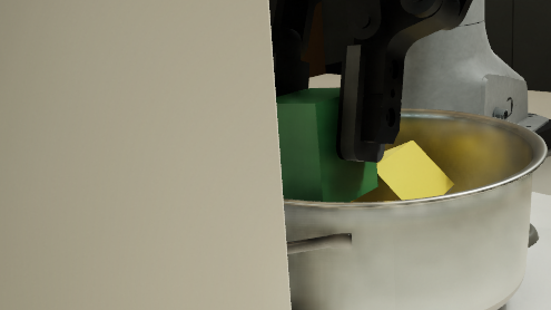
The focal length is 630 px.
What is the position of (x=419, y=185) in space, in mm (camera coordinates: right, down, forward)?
(56, 12, 251)

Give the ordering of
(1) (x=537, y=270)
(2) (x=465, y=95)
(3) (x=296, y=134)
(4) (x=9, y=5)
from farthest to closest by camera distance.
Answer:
(2) (x=465, y=95), (1) (x=537, y=270), (3) (x=296, y=134), (4) (x=9, y=5)

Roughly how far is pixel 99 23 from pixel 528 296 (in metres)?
0.18

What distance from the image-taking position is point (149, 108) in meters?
0.13

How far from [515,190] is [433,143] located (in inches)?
3.29

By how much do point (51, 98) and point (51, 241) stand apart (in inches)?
1.09

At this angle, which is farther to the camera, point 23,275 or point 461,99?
point 461,99

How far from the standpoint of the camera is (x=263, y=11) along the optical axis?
145 mm

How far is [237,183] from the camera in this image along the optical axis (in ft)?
0.49

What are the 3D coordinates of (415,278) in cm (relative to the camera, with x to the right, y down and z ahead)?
(4.1, 3.7, 19.1)

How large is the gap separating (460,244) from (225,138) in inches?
3.41

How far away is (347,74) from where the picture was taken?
210 millimetres

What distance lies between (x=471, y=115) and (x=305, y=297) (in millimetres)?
116

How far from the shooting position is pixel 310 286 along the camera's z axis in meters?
0.20

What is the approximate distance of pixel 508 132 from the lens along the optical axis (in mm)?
247

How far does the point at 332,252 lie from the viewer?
0.19m

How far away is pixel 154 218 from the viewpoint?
0.442 feet

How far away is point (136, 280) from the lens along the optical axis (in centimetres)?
13.4

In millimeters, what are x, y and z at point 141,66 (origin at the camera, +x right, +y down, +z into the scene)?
(-27, -18, 127)

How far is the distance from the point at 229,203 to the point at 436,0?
9.4 centimetres

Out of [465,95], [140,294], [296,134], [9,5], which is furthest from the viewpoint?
[465,95]

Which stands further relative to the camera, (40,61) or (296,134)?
(296,134)

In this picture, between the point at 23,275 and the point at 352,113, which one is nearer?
the point at 23,275
